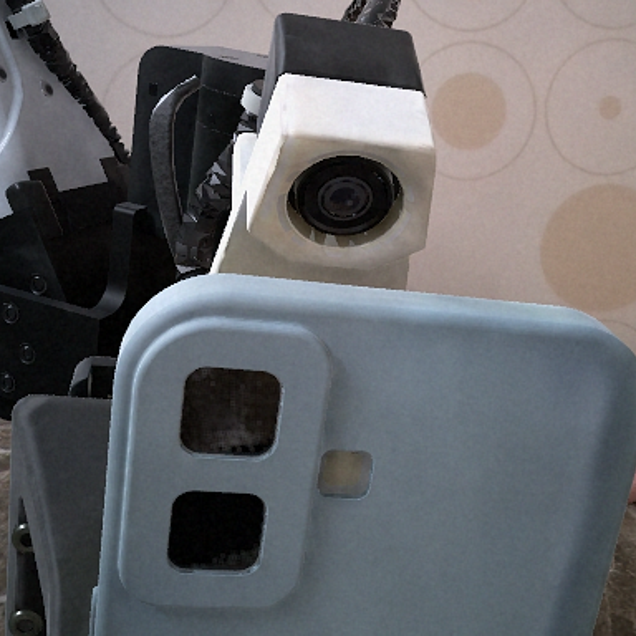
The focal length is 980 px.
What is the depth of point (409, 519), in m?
0.137
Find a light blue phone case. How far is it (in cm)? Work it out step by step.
Position in the image: (567, 406)
Edge pixels: (109, 449), (627, 500)
Apparent size = sqrt((627 - 109)**2 + (500 - 449)**2) = 521 px
True size ~ 7.3 cm
Distance = focal length * true size / apparent size = 980 * 7.3 / 521 = 13.7 cm
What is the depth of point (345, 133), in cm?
17.6
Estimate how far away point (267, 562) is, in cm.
13.3
